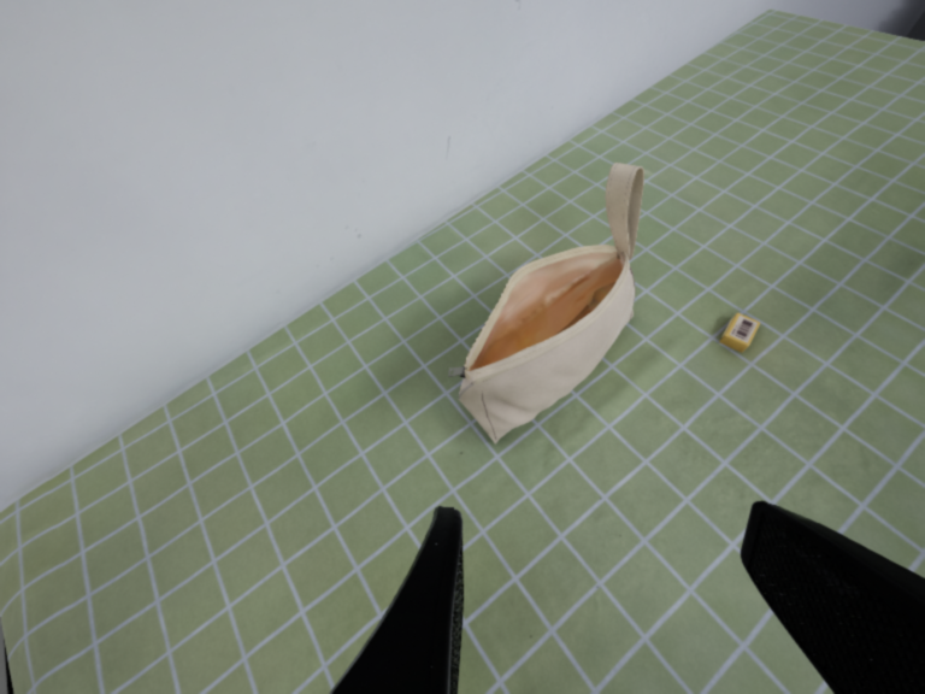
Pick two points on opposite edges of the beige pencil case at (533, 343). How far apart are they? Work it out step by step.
Physical size ≈ 20.2 cm
Edges: (470, 413), (638, 229)
Size in pixels = √((638 − 470)² + (413 − 229)²) = 249 px
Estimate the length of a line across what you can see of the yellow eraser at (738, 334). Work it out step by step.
Physical size ≈ 3.5 cm
Edges: (732, 348), (747, 317)
Size in pixels = √((747 − 732)² + (348 − 317)²) = 34 px
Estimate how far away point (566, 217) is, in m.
0.490
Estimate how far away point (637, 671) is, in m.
0.257
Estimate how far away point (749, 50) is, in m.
0.655
